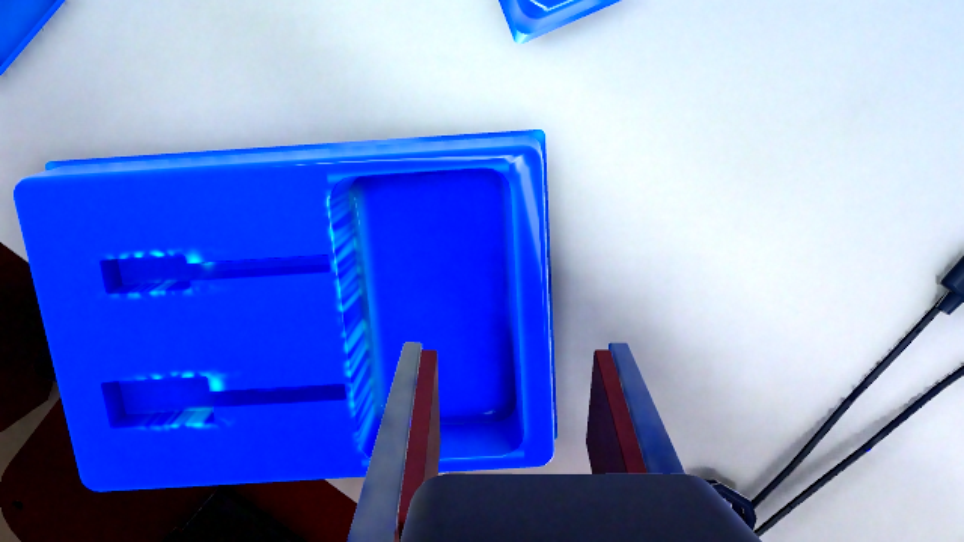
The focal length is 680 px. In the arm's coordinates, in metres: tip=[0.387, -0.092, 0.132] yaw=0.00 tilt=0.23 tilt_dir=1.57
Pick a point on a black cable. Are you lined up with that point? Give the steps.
Black cable: at (951, 298)
Spot straight below the gripper: (503, 290)
Gap right in the image: about 0.135 m
Gap up in the image: about -0.002 m
Image right, in the arm's axes = (cos(yaw), sin(yaw)) = (cos(0.00), sin(0.00)) = (1.000, 0.000)
Image up, in the arm's axes = (-sin(yaw), cos(yaw)) = (0.000, 1.000)
Move = gap right * image right + gap up * image up = 0.135 * (1.000, 0.000) + (-0.002) * (0.000, 1.000) = (0.135, -0.002) m
New position = tip + move = (0.387, -0.092) + (0.135, -0.002) = (0.522, -0.094) m
Length of the move = sqrt(0.135^2 + (-0.002)^2) = 0.135 m
Lined up (within 0.02 m)? 0.135 >= 0.02, so no
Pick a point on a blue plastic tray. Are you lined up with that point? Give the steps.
Blue plastic tray: at (318, 283)
Spot straight below the gripper: (503, 290)
Gap right in the image: about -0.052 m
Gap up in the image: about 0.008 m
Image right, in the arm's axes = (cos(yaw), sin(yaw)) = (cos(0.00), sin(0.00)) = (1.000, 0.000)
Image up, in the arm's axes = (-sin(yaw), cos(yaw)) = (0.000, 1.000)
Move = gap right * image right + gap up * image up = -0.052 * (1.000, 0.000) + 0.008 * (0.000, 1.000) = (-0.052, 0.008) m
New position = tip + move = (0.387, -0.092) + (-0.052, 0.008) = (0.335, -0.084) m
Length of the move = sqrt((-0.052)^2 + 0.008^2) = 0.053 m
Lined up (within 0.02 m)? 0.053 >= 0.02, so no
